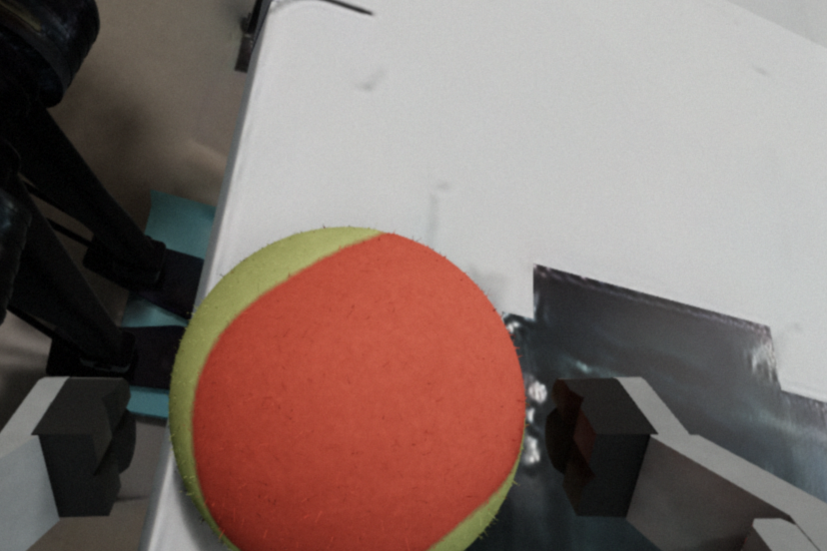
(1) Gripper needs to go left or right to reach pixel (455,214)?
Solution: right
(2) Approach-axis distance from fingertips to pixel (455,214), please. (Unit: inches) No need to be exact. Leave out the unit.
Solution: 3
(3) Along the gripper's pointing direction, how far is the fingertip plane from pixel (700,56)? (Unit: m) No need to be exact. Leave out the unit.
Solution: 0.17
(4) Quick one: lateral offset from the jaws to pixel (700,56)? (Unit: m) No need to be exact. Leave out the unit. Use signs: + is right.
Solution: 0.15
